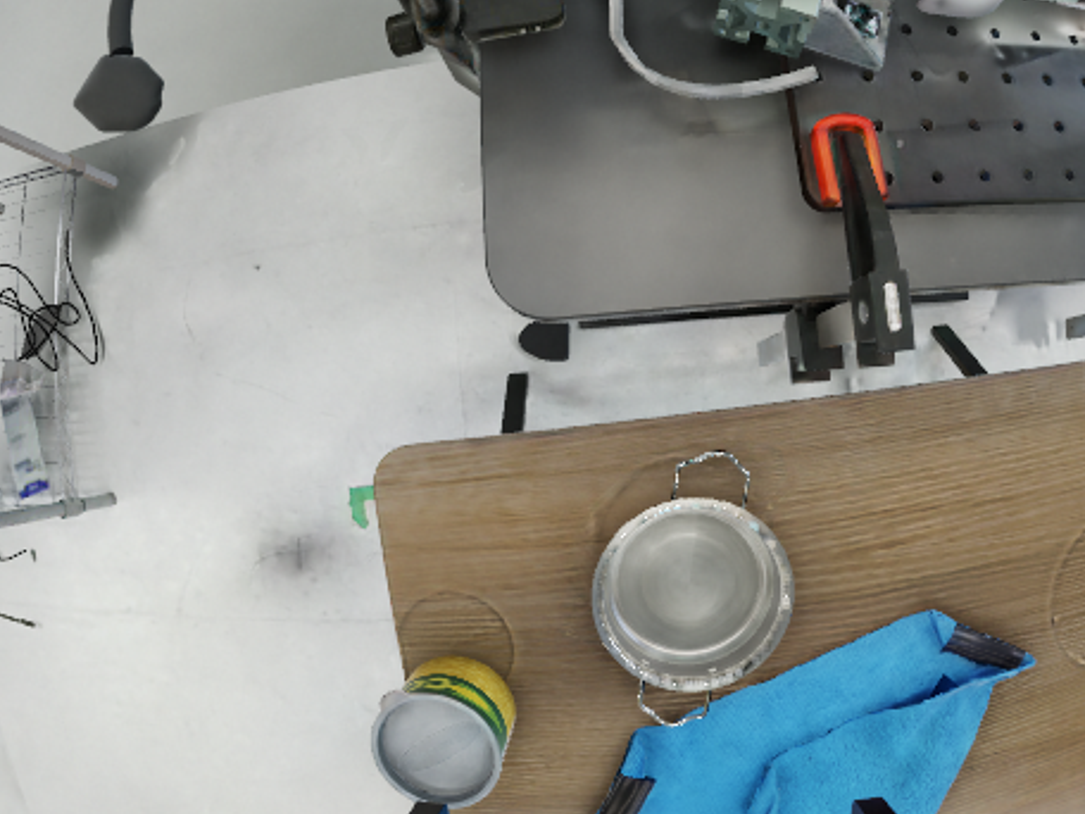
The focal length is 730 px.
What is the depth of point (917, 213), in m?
0.312
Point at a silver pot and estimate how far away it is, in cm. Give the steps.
Position in the image: (717, 608)
Endpoints: (618, 663), (761, 521)
Size in pixels = √((761 - 618)² + (663 - 521)²) = 202 px
Actual size ≈ 9.9 cm
Distance = focal length · actual size / size in pixels = 730 · 9.9 / 202 = 35.8 cm
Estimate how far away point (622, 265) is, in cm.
31.1
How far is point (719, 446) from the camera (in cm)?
37.2
